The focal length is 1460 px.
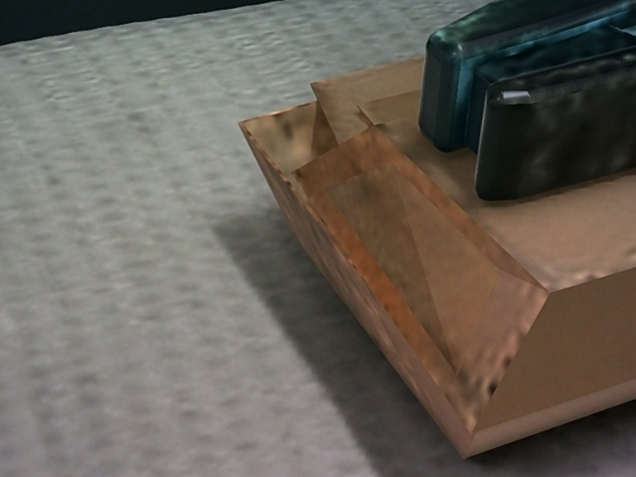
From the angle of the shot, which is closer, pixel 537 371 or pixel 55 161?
pixel 537 371

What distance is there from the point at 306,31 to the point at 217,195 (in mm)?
104

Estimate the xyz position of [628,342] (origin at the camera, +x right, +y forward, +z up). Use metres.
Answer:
(0.071, 0.330, -0.024)

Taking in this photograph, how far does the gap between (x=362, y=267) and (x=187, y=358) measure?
58mm

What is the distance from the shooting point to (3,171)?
1.489 feet

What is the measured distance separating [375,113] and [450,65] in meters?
0.084

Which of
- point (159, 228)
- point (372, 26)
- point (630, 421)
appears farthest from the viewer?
point (372, 26)

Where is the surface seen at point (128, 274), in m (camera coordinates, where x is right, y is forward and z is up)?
(-0.054, 0.416, -0.010)

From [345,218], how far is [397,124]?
1.16 inches

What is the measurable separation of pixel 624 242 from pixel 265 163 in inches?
4.69

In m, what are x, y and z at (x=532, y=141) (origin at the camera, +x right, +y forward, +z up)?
(0.048, 0.324, 0.022)

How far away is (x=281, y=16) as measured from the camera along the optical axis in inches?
21.01

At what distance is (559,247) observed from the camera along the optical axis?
324 millimetres

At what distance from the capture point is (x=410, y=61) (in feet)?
1.452

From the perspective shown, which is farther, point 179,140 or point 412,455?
point 179,140

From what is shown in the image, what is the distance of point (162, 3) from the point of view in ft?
2.089

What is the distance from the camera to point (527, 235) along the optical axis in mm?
327

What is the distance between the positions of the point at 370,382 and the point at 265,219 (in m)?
0.075

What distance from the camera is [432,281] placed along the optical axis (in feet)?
1.113

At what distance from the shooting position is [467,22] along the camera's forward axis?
0.339 meters

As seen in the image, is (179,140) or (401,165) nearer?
(401,165)

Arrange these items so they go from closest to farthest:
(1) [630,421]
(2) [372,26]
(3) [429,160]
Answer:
1. (3) [429,160]
2. (1) [630,421]
3. (2) [372,26]

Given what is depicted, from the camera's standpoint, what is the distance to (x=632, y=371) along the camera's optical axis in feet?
1.101
